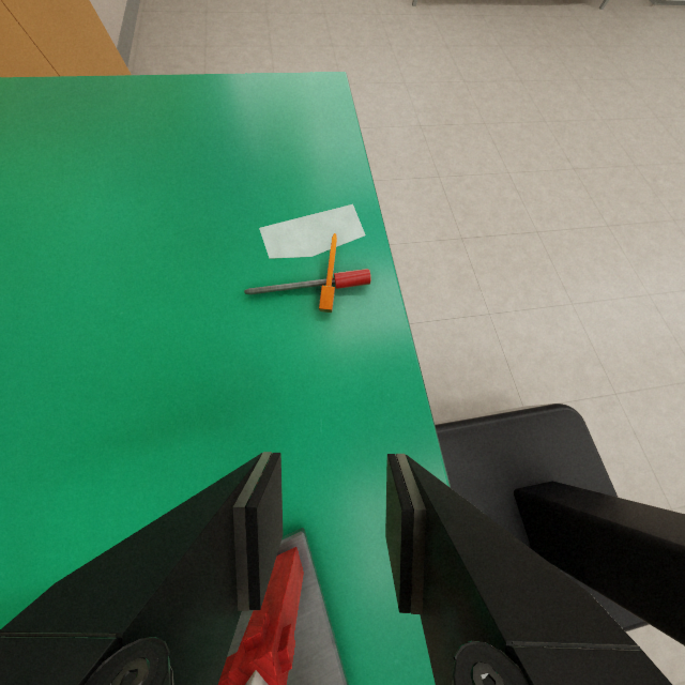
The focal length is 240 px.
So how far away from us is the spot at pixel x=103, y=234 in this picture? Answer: about 0.246 meters
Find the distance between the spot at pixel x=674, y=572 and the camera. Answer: about 0.386 meters
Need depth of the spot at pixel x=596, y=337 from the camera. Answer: about 1.175 meters
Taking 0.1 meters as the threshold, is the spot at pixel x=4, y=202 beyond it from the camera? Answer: yes
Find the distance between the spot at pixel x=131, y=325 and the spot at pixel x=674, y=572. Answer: about 0.826 meters
